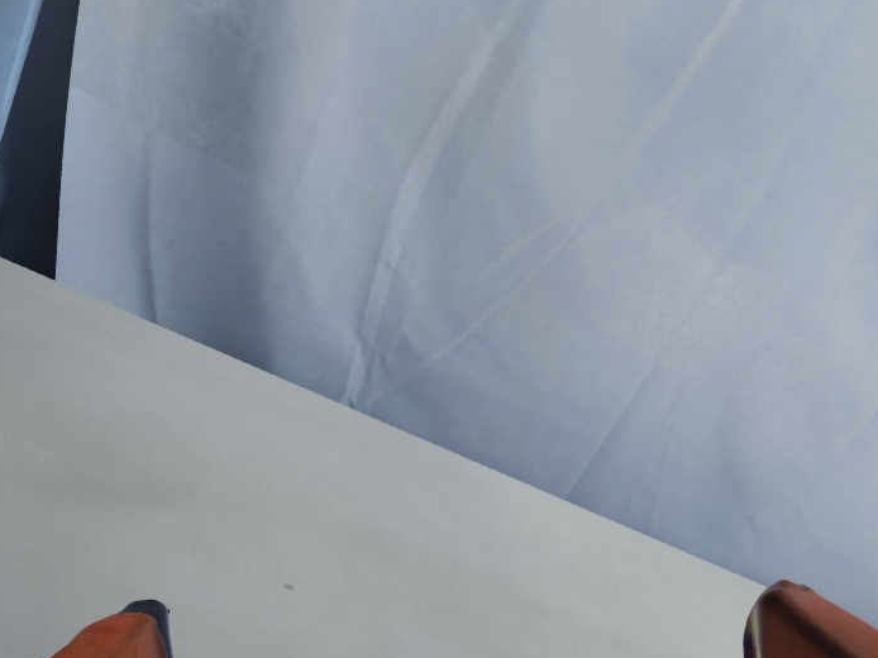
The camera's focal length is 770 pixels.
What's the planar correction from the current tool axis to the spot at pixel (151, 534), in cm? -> The gripper should go 16.8 centimeters to the left and 14.6 centimeters down.
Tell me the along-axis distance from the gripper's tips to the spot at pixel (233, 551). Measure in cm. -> About 31.8 centimeters, forward only.
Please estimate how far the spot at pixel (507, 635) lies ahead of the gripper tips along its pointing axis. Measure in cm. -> The spot at pixel (507, 635) is 35.5 centimeters ahead.
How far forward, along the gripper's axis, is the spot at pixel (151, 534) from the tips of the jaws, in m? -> 0.302 meters along the approach axis.
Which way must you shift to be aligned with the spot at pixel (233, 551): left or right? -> Should be left.
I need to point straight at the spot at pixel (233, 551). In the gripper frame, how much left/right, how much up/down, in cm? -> The sideways and vertical offset from the gripper's axis to the spot at pixel (233, 551) is 12.5 centimeters to the left and 16.6 centimeters down.
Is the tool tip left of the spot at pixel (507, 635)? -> yes
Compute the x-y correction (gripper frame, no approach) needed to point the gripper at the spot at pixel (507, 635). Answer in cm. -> The alignment correction needed for the spot at pixel (507, 635) in the tool frame is 4.5 centimeters to the right and 24.8 centimeters down.
